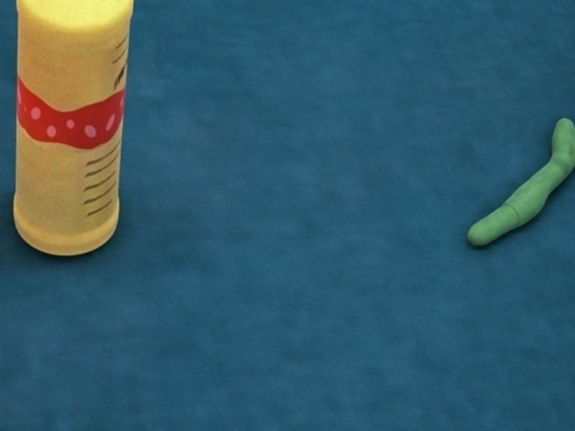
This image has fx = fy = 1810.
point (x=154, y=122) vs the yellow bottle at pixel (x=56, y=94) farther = Point (x=154, y=122).
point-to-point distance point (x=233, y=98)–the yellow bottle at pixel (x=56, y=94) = 23.0 cm.
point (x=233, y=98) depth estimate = 119.3 cm.
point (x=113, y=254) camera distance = 109.1 cm.
